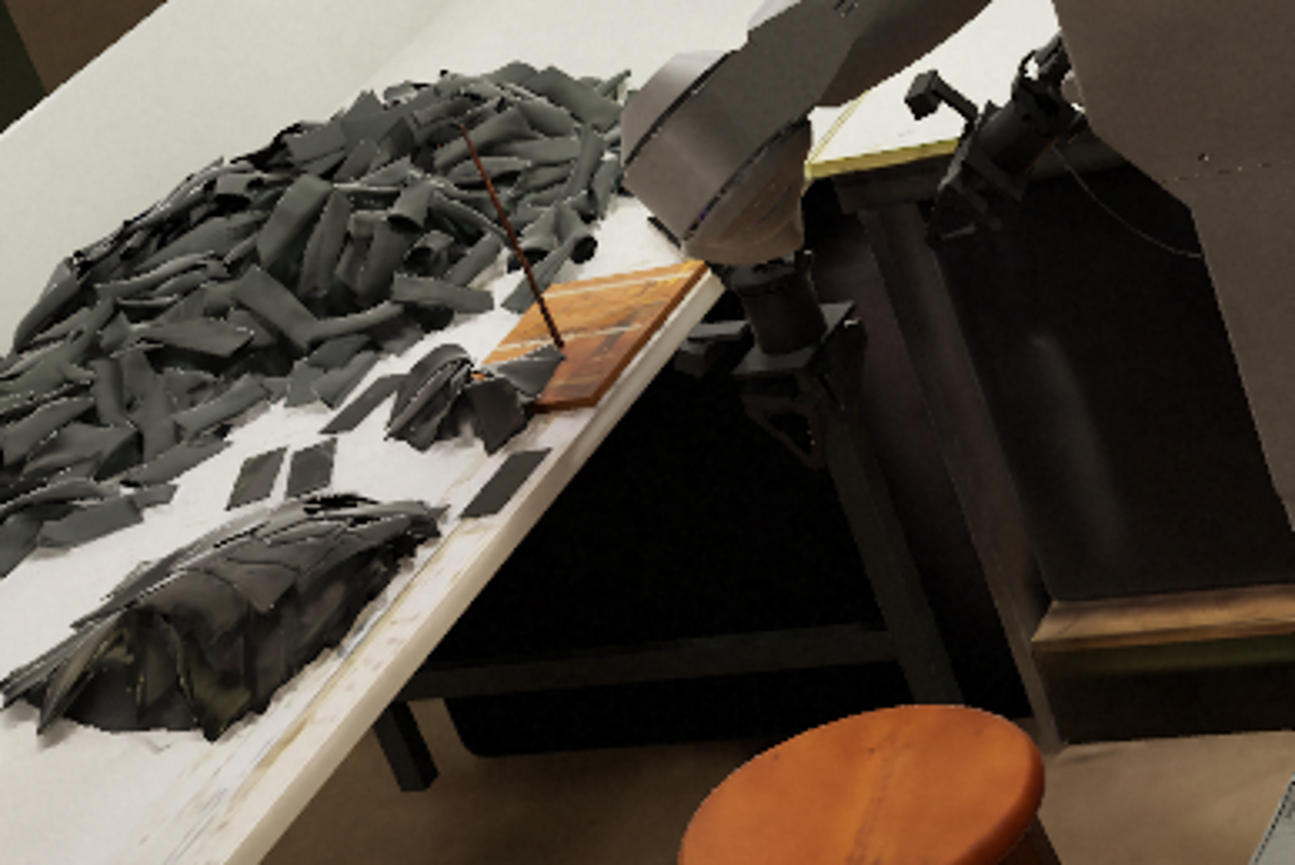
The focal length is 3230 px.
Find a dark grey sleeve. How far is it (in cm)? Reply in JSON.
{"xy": [465, 298], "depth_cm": 327.6}
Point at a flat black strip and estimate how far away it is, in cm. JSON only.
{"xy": [505, 482], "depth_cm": 285.6}
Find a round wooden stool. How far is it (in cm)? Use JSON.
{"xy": [859, 836], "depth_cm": 243.8}
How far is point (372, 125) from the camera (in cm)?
355.9
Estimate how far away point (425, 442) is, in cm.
300.5
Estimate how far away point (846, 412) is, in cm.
263.0
